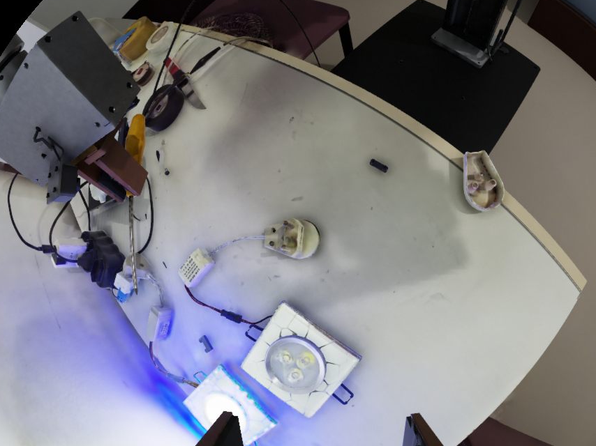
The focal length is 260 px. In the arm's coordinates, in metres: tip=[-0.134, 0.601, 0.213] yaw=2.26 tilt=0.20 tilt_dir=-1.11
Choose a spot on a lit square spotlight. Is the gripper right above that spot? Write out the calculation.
Lit square spotlight: pixel (211, 397)
Where the gripper would land: (350, 358)
Offset right in the image ~ -0.144 m
Offset up in the image ~ -0.063 m
Image right, in the arm's axes = (cos(yaw), sin(yaw)) = (cos(2.26), sin(2.26)) = (-0.636, 0.772)
Image up, in the arm's axes = (-sin(yaw), cos(yaw)) = (-0.772, -0.636)
Move = offset right * image right + offset up * image up = -0.144 * (-0.636, 0.772) + (-0.063) * (-0.772, -0.636) = (0.140, -0.071) m
Target = tip + move = (-0.134, 0.601) + (0.140, -0.071) = (0.006, 0.530) m
Length of the move = sqrt(0.140**2 + (-0.071)**2) = 0.157 m
Lined up (within 0.02 m)? 0.157 >= 0.02, so no
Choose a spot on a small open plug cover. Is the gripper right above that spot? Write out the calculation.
Small open plug cover: pixel (486, 180)
Where the gripper would land: (350, 358)
Offset right in the image ~ 0.124 m
Offset up in the image ~ 0.155 m
Image right, in the arm's axes = (cos(yaw), sin(yaw)) = (cos(2.26), sin(2.26)) = (-0.636, 0.772)
Image up, in the arm's axes = (-sin(yaw), cos(yaw)) = (-0.772, -0.636)
Move = offset right * image right + offset up * image up = 0.124 * (-0.636, 0.772) + 0.155 * (-0.772, -0.636) = (-0.199, -0.003) m
Target = tip + move = (-0.134, 0.601) + (-0.199, -0.003) = (-0.333, 0.598) m
Length of the move = sqrt((-0.199)**2 + (-0.003)**2) = 0.199 m
Lined up (within 0.02 m)? 0.199 >= 0.02, so no
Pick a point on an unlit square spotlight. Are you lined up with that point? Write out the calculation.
Unlit square spotlight: pixel (313, 371)
Where the gripper would land: (350, 358)
Offset right in the image ~ -0.031 m
Offset up in the image ~ -0.014 m
Image right, in the arm's axes = (cos(yaw), sin(yaw)) = (cos(2.26), sin(2.26)) = (-0.636, 0.772)
Image up, in the arm's axes = (-sin(yaw), cos(yaw)) = (-0.772, -0.636)
Move = offset right * image right + offset up * image up = -0.031 * (-0.636, 0.772) + (-0.014) * (-0.772, -0.636) = (0.031, -0.015) m
Target = tip + move = (-0.134, 0.601) + (0.031, -0.015) = (-0.103, 0.586) m
Length of the move = sqrt(0.031**2 + (-0.015)**2) = 0.034 m
Lined up (within 0.02 m)? 0.034 >= 0.02, so no
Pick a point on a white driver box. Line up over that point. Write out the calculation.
White driver box: pixel (192, 275)
Where the gripper would land: (350, 358)
Offset right in the image ~ -0.156 m
Offset up in the image ~ 0.067 m
Image right, in the arm's axes = (cos(yaw), sin(yaw)) = (cos(2.26), sin(2.26)) = (-0.636, 0.772)
Image up, in the arm's axes = (-sin(yaw), cos(yaw)) = (-0.772, -0.636)
Move = offset right * image right + offset up * image up = -0.156 * (-0.636, 0.772) + 0.067 * (-0.772, -0.636) = (0.047, -0.163) m
Target = tip + move = (-0.134, 0.601) + (0.047, -0.163) = (-0.087, 0.438) m
Length of the move = sqrt(0.047**2 + (-0.163)**2) = 0.170 m
Lined up before the move (within 0.02 m)? 0.170 >= 0.02, so no
